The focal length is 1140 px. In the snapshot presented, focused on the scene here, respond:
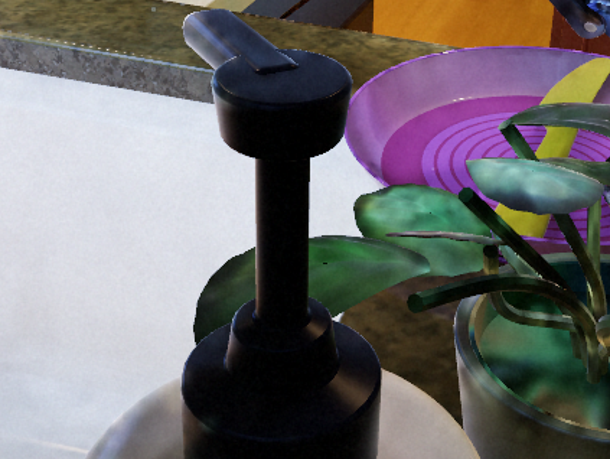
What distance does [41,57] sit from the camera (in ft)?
2.076

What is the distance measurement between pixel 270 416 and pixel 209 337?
0.81 inches

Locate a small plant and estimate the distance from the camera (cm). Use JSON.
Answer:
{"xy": [553, 357], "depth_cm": 30.6}

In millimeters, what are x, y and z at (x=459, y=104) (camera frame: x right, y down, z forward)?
(76, -62, 561)

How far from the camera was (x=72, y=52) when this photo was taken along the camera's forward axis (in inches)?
24.57

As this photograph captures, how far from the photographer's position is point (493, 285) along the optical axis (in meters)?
0.231

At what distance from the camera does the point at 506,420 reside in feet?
0.915

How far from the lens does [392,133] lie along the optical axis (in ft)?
1.747

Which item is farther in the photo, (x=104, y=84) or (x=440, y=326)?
(x=104, y=84)

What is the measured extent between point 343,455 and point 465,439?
0.102ft

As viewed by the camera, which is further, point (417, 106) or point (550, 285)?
point (417, 106)

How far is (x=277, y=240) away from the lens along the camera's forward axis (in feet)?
0.503

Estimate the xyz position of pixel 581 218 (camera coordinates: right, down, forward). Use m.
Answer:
(0.115, -0.004, 0.469)

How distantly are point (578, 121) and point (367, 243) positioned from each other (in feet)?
0.203

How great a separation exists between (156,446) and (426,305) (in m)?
0.058

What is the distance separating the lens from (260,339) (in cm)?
16.0

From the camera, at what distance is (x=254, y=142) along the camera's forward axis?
5.54 inches
